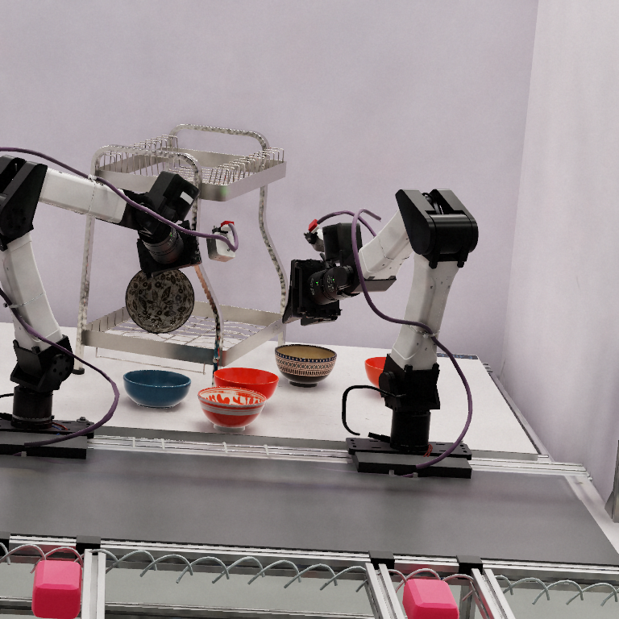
The distance separating the blue bowl located at (x=168, y=396) and the red white patterned bowl located at (x=243, y=409) is roughly 0.2 m.
The distance separating the silver dish rack located at (x=272, y=172) and point (x=463, y=164) is roughly 0.5 m.
The distance separating point (x=534, y=372) and point (x=317, y=593) is roughly 1.3 m.
The distance separating point (x=580, y=238) and point (x=574, y=578) is roughly 0.8 m.
The distance separating point (x=10, y=47) and point (x=606, y=99) is roughly 1.2 m.
